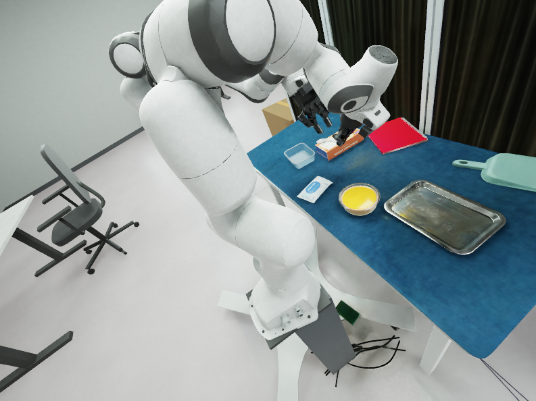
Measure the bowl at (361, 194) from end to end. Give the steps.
Actual size ≈ 12.8 cm
Edges: (346, 211), (372, 185)
Apparent size = √((372 − 346)² + (211 − 185)²) = 37 px
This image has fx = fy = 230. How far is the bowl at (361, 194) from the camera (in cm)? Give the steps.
Depth = focal length × actual size ÷ apparent size = 230 × 12.8 ÷ 37 = 79.6 cm
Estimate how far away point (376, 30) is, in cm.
99.5
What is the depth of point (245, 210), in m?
0.43
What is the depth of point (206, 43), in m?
0.23
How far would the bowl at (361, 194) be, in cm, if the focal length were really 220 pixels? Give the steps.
Depth = focal length × actual size ÷ apparent size = 220 × 12.8 ÷ 37 = 76.1 cm
